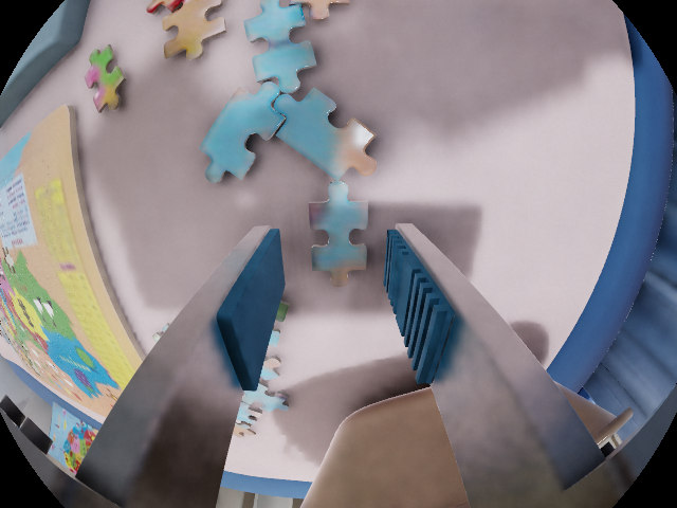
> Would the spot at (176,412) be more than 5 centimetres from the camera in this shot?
No
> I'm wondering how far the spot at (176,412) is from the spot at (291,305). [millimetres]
Roughly 87 millimetres in a straight line.
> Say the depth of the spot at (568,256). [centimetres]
It's 10.5 centimetres away.
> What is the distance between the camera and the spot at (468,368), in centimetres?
Roughly 3.4 centimetres.
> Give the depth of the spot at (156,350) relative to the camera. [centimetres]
I'd estimate 2.9 centimetres.
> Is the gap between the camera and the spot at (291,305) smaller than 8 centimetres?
No
